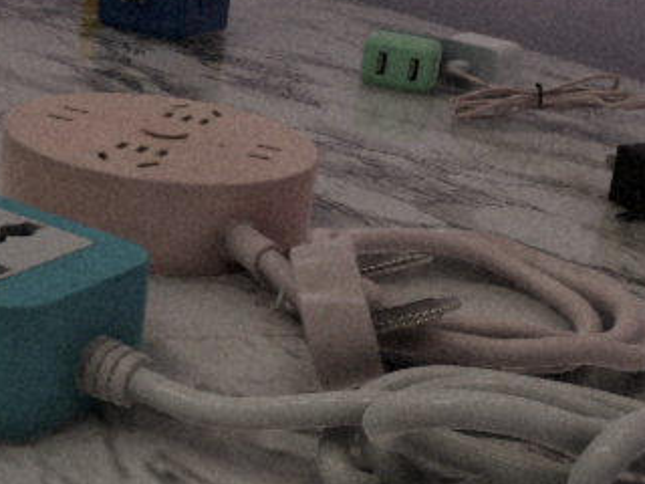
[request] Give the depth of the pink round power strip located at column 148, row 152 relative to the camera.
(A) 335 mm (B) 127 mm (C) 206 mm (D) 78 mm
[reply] A
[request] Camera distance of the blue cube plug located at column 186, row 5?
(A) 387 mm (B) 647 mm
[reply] B
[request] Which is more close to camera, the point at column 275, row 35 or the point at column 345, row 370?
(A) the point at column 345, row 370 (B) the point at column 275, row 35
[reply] A
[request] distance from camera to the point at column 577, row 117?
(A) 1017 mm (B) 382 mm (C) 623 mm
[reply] C
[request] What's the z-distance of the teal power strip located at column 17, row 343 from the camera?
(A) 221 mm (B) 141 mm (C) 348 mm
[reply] A
